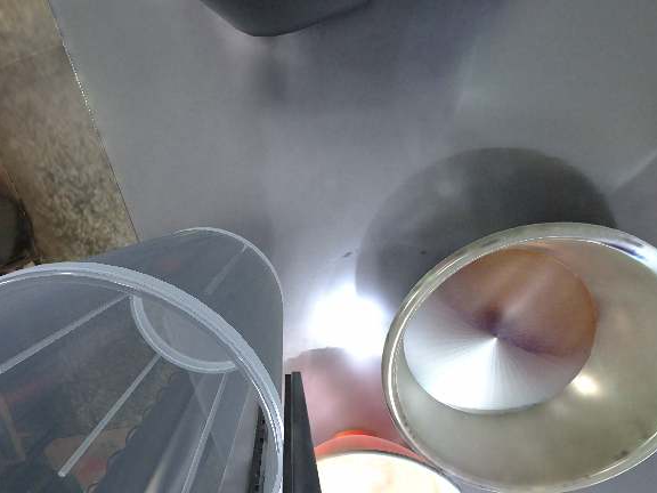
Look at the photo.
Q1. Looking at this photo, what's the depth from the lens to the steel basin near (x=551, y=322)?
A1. About 12.3 in

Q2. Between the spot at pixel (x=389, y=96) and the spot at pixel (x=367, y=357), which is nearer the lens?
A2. The spot at pixel (x=389, y=96)

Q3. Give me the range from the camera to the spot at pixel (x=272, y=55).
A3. About 10.8 in

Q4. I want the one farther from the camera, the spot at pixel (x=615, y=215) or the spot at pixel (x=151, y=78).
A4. The spot at pixel (x=615, y=215)

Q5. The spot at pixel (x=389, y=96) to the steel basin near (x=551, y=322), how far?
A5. About 10.0 in

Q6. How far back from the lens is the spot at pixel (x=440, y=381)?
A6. About 12.7 in

